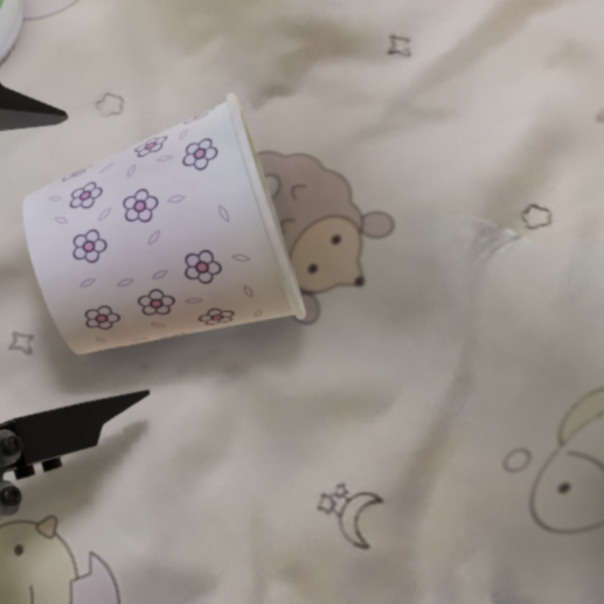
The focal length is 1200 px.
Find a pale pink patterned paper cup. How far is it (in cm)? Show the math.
Location: (118, 240)
Opposite edges: (38, 282), (273, 204)
Size in pixels = √((273 − 38)² + (282 − 204)²) = 248 px
Real size ≈ 7.3 cm
Distance = focal length × real size ÷ size in pixels = 1200 × 7.3 ÷ 248 = 35.3 cm
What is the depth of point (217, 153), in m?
0.347
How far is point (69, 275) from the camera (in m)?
0.355
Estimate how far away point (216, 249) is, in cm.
34.6
